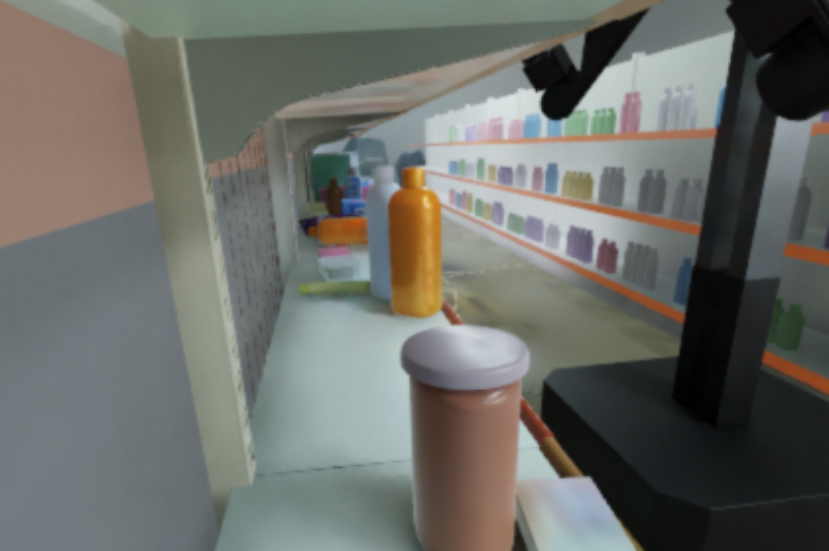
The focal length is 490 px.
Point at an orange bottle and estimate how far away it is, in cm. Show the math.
Pixel: (408, 243)
Edge pixels: (413, 189), (416, 318)
Apparent size = sqrt((416 - 413)**2 + (318 - 189)**2) = 129 px
Real size ~ 20.4 cm
Distance from the camera = focal length * real size / apparent size = 490 * 20.4 / 129 = 77.5 cm
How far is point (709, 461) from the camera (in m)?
1.01
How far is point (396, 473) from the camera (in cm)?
43.2
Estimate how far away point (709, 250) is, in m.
1.09
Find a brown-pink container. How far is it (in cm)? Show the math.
Pixel: (444, 365)
Edge pixels: (411, 450), (517, 450)
Apparent size = 517 - 411 = 106 px
Real size ~ 6.7 cm
Distance from the camera = focal length * real size / apparent size = 490 * 6.7 / 106 = 31.0 cm
